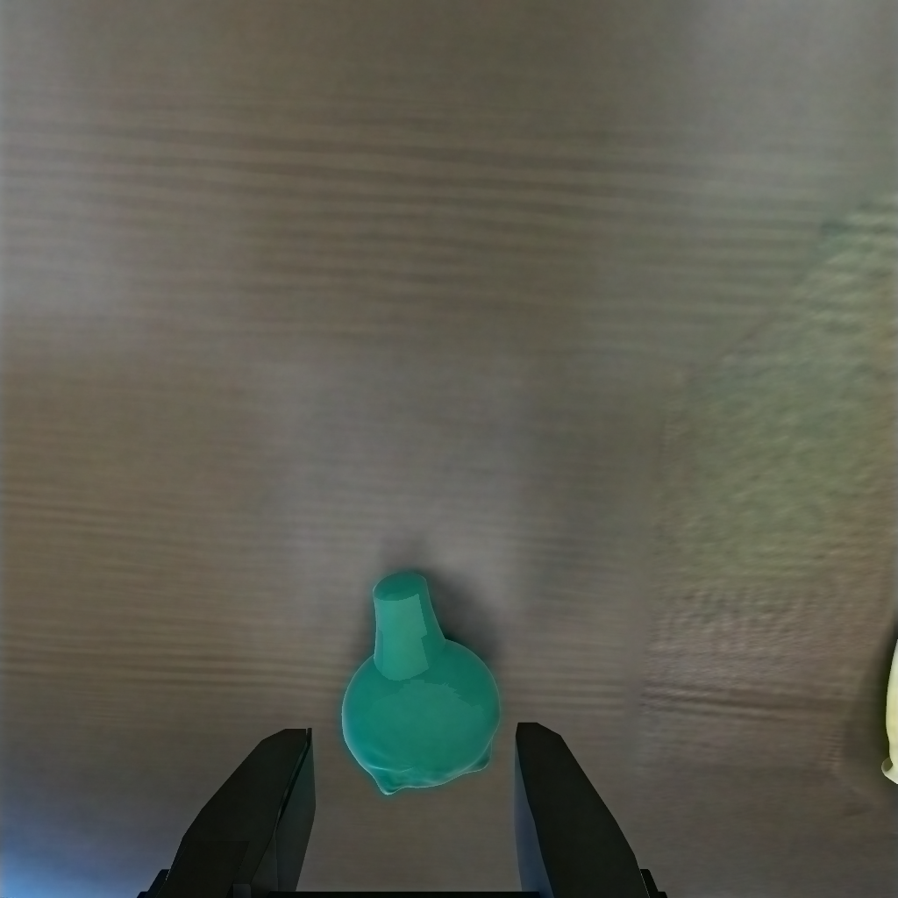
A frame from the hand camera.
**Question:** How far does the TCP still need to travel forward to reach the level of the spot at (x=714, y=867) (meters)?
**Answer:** 0.054 m forward.

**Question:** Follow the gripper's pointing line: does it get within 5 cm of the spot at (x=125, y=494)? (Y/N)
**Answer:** N

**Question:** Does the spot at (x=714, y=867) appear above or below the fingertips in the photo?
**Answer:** The spot at (x=714, y=867) appears below the fingertips in the photo.

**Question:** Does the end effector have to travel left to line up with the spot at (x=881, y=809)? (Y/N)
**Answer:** N

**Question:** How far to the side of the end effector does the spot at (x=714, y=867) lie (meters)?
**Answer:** 0.114 m to the right or so.

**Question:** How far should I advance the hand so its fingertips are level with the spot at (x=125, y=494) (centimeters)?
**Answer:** Roughly 1.3 cm ahead of the tips.

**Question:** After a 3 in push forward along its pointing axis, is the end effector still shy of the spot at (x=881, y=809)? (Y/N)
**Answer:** N

